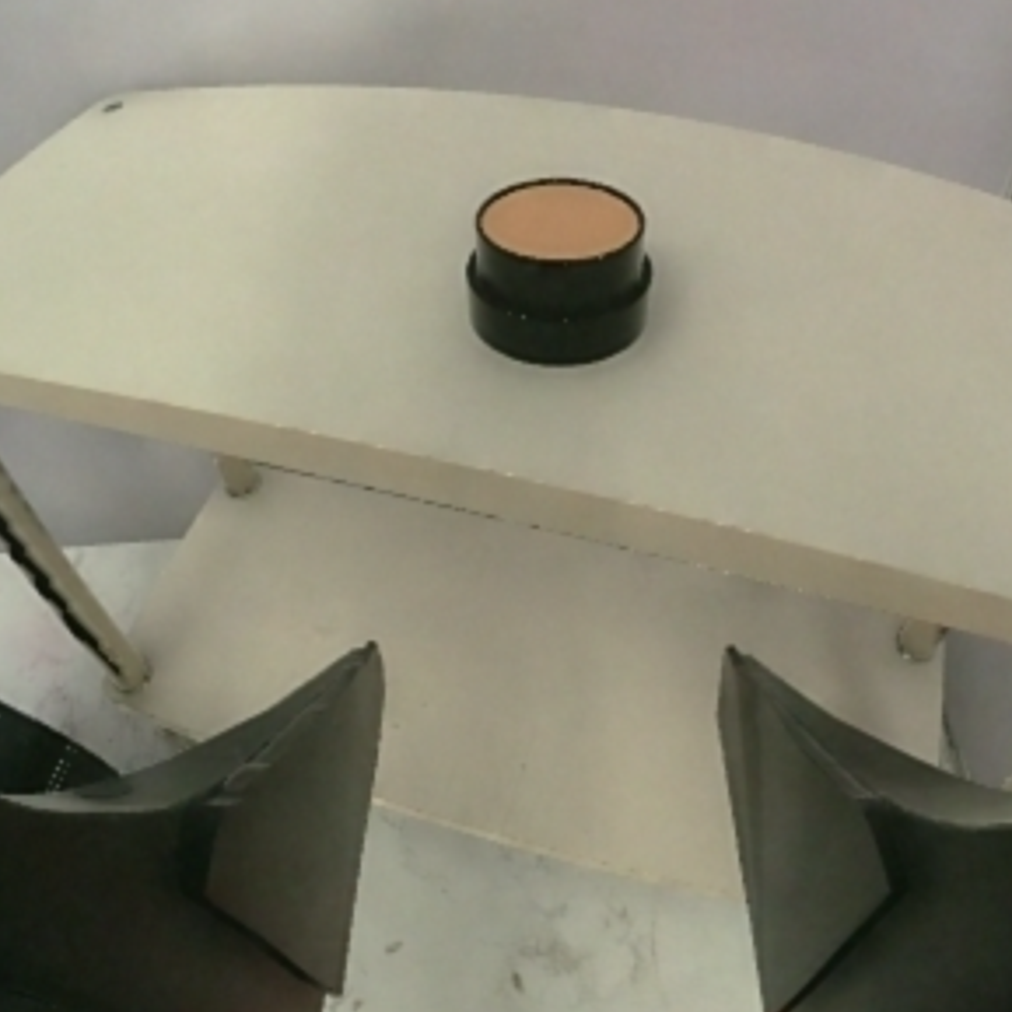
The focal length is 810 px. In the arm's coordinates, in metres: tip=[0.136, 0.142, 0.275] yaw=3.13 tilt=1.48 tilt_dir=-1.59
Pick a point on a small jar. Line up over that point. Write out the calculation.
Small jar: at (586, 285)
Spot straight below the gripper: (552, 937)
Offset right in the picture ~ 0.008 m
Offset up in the picture ~ 0.080 m
Picture right, in the arm's axes = (cos(yaw), sin(yaw)) = (cos(3.13), sin(3.13)) = (-1.000, 0.012)
Picture up, in the arm's axes = (-sin(yaw), cos(yaw)) = (-0.012, -1.000)
Move = offset right * picture right + offset up * picture up = 0.008 * (-1.000, 0.012) + 0.080 * (-0.012, -1.000) = (-0.009, -0.080) m
Goal = tip + move = (0.136, 0.142) + (-0.009, -0.080) = (0.127, 0.062) m
Length of the move = sqrt((-0.009)**2 + (-0.080)**2) = 0.081 m
Lined up to begin with (within 0.02 m)? 0.081 >= 0.02, so no
